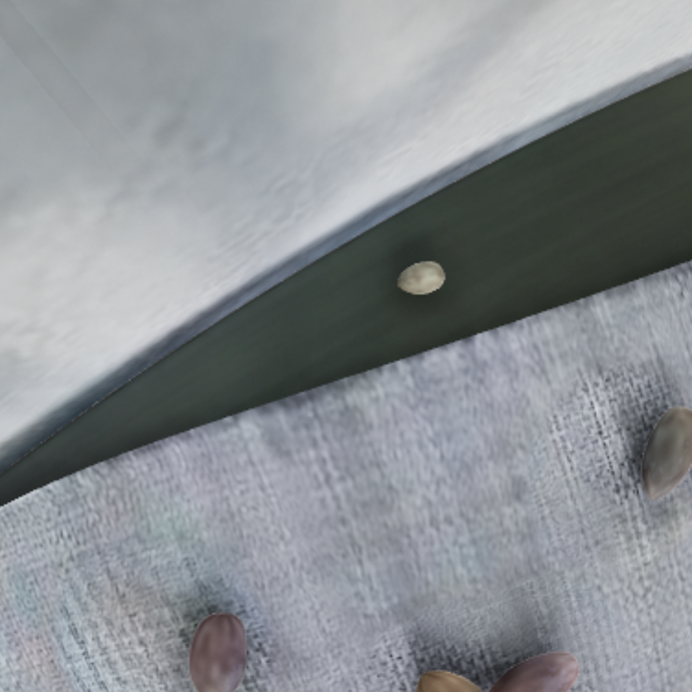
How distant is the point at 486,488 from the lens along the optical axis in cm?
10.6

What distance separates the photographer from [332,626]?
102 mm

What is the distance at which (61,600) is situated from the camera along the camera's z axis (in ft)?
0.322

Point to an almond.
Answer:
(672, 464)

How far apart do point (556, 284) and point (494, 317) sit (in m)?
0.015

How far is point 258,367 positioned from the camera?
106 millimetres

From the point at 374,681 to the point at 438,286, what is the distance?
2.93 inches

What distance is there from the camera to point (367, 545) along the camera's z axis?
0.104 meters

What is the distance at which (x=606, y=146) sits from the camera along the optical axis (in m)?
0.115

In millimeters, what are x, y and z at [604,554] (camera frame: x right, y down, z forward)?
(51, 39, 106)

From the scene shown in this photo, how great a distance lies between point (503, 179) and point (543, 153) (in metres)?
0.011

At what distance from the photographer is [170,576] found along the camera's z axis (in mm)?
100

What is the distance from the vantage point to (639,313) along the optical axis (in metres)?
0.110

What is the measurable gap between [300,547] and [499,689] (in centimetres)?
4.7

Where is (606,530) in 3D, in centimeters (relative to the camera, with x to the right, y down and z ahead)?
(5.1, 3.4, 10.7)
